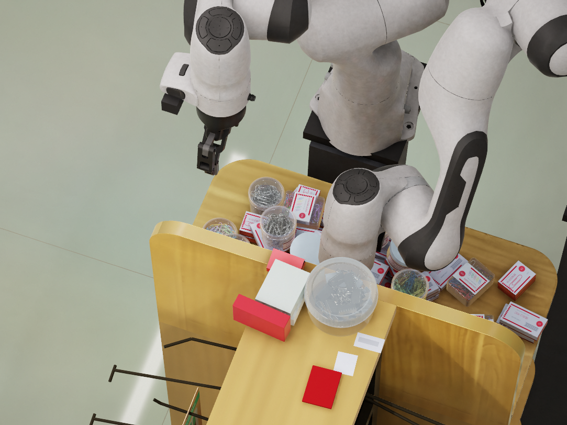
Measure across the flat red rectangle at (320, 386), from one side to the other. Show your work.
Physical size ≈ 4.5 cm
Opposite edges: (307, 382), (336, 391)
Size in the image = √((336 − 307)² + (391 − 382)²) = 30 px
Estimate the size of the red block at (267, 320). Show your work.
Physical size ≈ 9.6 cm
Opposite edges: (232, 305), (290, 330)
Size in the image = √((290 − 232)² + (330 − 305)²) = 63 px
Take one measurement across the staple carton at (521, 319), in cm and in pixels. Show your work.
Physical size ≈ 7.0 cm
Opposite edges: (504, 311), (542, 330)
Size in the image = √((542 − 504)² + (330 − 311)²) = 42 px
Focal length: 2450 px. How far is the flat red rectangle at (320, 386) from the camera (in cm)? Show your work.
Distance = focal length × physical size ÷ size in the image = 2450 × 4.5 ÷ 30 = 367.5 cm
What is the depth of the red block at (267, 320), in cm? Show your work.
Distance = focal length × physical size ÷ size in the image = 2450 × 9.6 ÷ 63 = 373.3 cm
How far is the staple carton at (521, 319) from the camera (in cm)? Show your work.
Distance = focal length × physical size ÷ size in the image = 2450 × 7.0 ÷ 42 = 408.3 cm
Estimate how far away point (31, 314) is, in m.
5.08
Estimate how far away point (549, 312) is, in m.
4.37
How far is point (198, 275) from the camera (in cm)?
383.3
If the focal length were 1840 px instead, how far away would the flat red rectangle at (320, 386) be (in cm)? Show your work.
Distance = focal length × physical size ÷ size in the image = 1840 × 4.5 ÷ 30 = 276.0 cm
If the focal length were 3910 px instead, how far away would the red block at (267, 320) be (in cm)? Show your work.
Distance = focal length × physical size ÷ size in the image = 3910 × 9.6 ÷ 63 = 595.8 cm
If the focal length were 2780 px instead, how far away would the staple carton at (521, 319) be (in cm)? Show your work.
Distance = focal length × physical size ÷ size in the image = 2780 × 7.0 ÷ 42 = 463.3 cm
